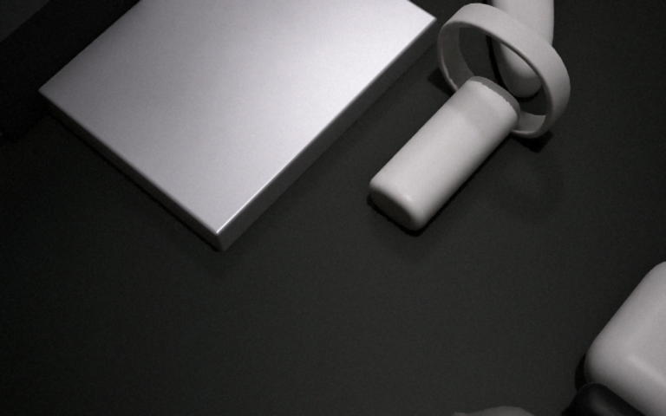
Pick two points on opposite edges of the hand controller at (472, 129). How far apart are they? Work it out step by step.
True span ≈ 13.1 cm
Endpoints: (425, 224), (525, 24)
Apparent span = sqrt((525 - 425)^2 + (224 - 24)^2) = 224 px
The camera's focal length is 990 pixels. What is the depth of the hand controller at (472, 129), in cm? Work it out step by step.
Distance = focal length * true span / apparent span = 990 * 13.1 / 224 = 57.9 cm
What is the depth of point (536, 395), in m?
0.558
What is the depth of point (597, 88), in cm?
65.3
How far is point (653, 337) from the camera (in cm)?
51.7
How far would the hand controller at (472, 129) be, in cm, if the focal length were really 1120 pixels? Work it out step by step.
Distance = focal length * true span / apparent span = 1120 * 13.1 / 224 = 65.5 cm
